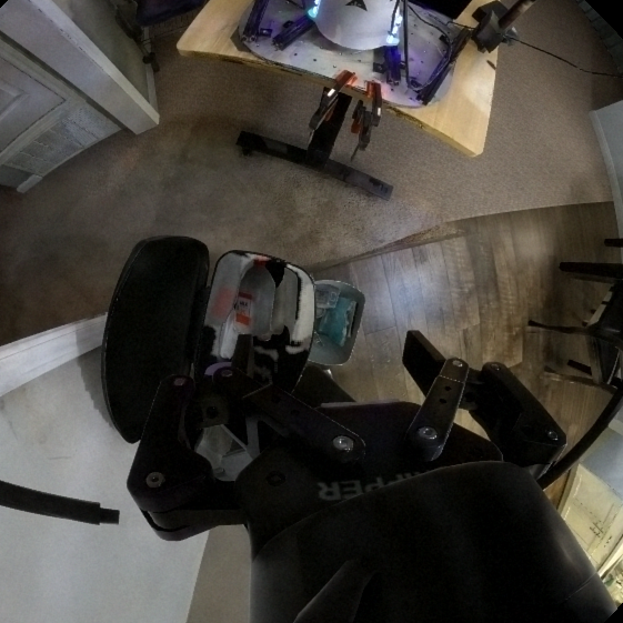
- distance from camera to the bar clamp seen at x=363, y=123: 51.1 centimeters
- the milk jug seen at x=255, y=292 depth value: 92.3 centimeters
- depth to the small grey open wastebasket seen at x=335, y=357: 106.0 centimeters
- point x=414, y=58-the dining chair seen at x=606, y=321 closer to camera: Point x=414, y=58
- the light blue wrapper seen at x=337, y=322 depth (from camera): 115.9 centimeters
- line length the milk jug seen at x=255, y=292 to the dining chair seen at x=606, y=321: 158.2 centimeters
